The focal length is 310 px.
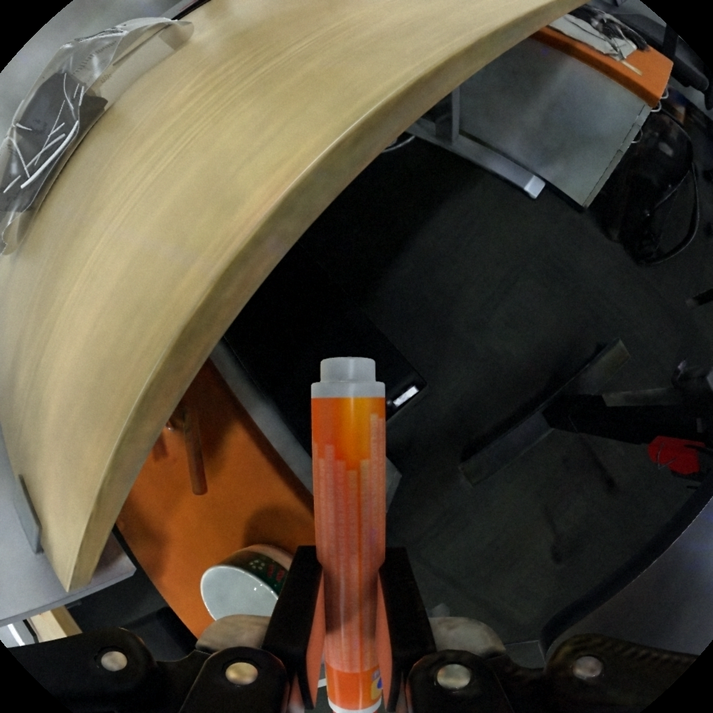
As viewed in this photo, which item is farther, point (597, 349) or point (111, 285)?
point (597, 349)

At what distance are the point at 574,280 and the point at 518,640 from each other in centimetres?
126.3

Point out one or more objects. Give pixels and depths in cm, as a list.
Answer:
- rucksack [654,186]: 49.8 cm
- clear plastic bag [76,136]: 18.5 cm
- orange marker [359,461]: 5.8 cm
- pedestal [576,138]: 58.0 cm

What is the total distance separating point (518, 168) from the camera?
86.9 centimetres

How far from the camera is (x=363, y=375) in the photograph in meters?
0.06

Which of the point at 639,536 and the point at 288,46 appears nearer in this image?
the point at 288,46

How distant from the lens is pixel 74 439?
126 mm

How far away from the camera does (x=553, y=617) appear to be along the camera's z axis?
9.8cm

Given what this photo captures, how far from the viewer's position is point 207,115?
0.433 ft

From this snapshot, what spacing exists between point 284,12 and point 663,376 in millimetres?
1271

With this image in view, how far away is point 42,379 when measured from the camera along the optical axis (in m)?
0.14

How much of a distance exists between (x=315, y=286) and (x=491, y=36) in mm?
440

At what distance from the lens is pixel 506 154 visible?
0.91 metres

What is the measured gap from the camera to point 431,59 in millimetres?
103

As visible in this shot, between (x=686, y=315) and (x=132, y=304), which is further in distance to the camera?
(x=686, y=315)

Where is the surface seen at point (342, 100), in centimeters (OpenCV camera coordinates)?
(-0.6, -11.6, 10.9)

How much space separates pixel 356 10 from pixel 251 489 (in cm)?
49.4

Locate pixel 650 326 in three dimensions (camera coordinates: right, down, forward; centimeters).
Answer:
(98.9, -10.2, 72.3)
